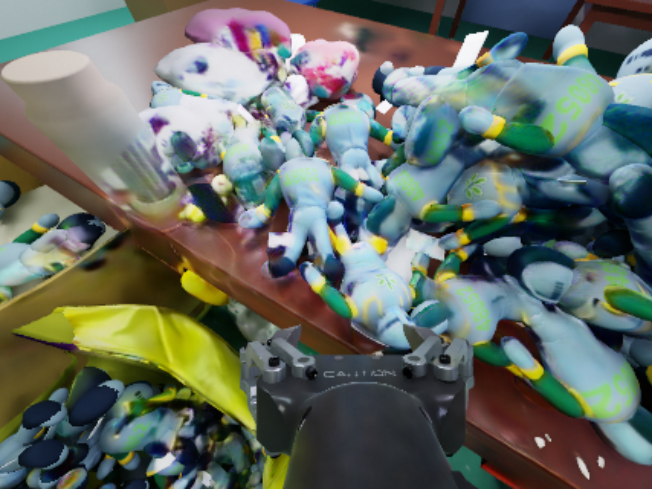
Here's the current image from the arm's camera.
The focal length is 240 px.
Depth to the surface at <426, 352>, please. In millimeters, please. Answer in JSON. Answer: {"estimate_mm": 116}
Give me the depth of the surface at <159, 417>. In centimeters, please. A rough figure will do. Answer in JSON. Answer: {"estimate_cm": 56}
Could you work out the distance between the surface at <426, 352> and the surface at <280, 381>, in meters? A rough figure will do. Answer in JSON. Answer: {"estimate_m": 0.07}
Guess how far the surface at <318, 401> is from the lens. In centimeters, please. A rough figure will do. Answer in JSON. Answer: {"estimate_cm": 8}
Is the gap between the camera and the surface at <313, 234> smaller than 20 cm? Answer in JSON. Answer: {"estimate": false}
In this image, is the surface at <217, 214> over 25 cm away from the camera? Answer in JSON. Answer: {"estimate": true}
